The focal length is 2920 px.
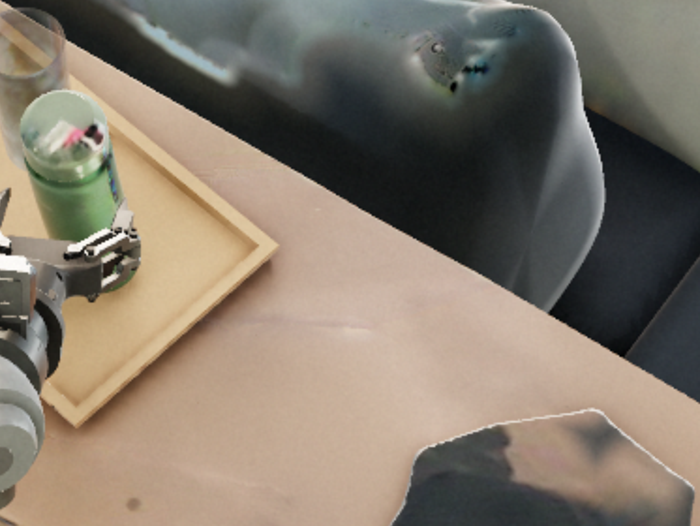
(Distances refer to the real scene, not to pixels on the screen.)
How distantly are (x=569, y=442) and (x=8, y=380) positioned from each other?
0.530 m

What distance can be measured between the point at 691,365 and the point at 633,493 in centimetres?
72.3

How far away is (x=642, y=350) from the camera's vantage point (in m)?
2.933

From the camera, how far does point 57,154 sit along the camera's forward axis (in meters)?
2.185

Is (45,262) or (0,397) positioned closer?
(0,397)

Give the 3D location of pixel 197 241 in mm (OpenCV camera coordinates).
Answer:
(-124, -18, 2384)

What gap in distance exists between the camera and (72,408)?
229.3 cm

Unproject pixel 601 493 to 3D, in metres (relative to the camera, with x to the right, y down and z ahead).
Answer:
(0.192, 0.175, 2.224)

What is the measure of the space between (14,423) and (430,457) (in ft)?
1.530

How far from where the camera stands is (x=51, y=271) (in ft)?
6.789

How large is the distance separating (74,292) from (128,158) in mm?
354

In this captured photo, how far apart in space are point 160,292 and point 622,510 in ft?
1.389

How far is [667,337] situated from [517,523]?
76.0cm

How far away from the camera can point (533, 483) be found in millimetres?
2234

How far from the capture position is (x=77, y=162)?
219.0cm

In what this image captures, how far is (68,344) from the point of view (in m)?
2.335

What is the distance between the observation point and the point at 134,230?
215.5cm

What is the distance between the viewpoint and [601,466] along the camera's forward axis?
2.240 meters

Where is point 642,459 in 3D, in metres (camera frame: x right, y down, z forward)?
(0.225, 0.151, 2.239)
